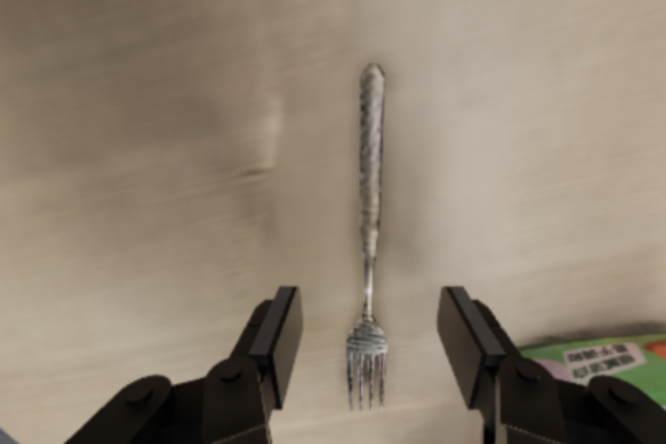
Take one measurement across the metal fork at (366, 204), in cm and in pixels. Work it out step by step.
Real size ~ 13.7 cm
Edge pixels: (366, 66), (366, 354)
Size in the image = 354 - 66 = 288 px
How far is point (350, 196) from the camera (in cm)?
13.1
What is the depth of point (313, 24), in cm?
10.3
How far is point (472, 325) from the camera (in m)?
0.089
